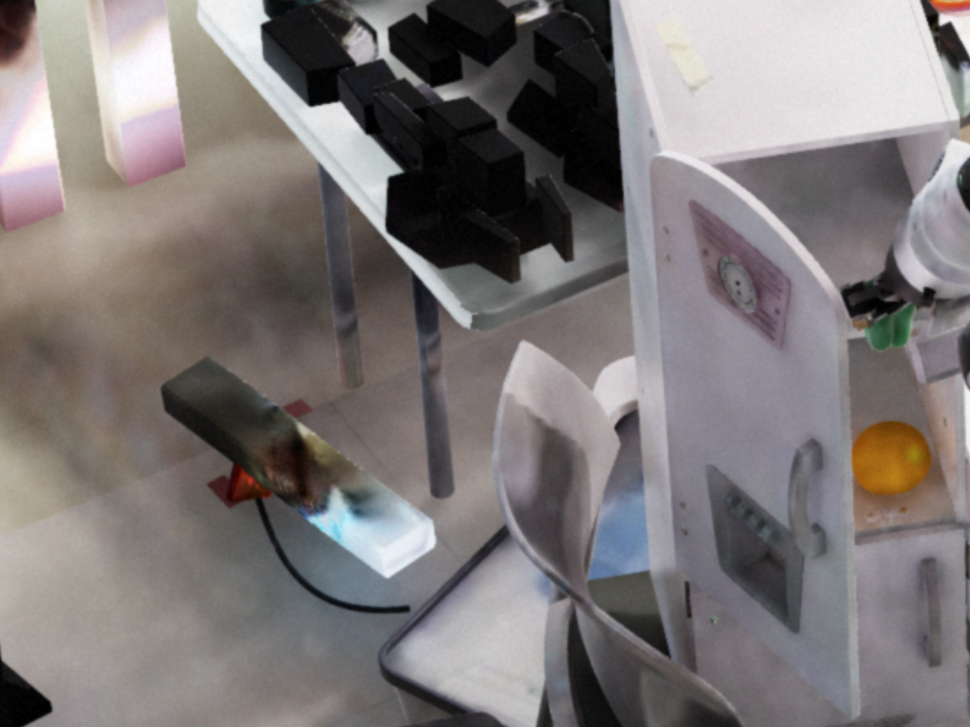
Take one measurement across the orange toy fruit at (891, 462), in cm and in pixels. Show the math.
Real size ≈ 6.6 cm
Endpoints: (891, 421), (891, 494)
Size in the image = 494 − 421 = 73 px
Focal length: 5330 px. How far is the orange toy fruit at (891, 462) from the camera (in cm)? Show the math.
Distance = focal length × real size / size in the image = 5330 × 6.6 / 73 = 481.9 cm
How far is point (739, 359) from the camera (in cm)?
449.6
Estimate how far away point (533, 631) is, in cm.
564.8
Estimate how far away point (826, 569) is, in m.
4.547
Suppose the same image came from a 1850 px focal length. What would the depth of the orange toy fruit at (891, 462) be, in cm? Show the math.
Distance = focal length × real size / size in the image = 1850 × 6.6 / 73 = 167.3 cm
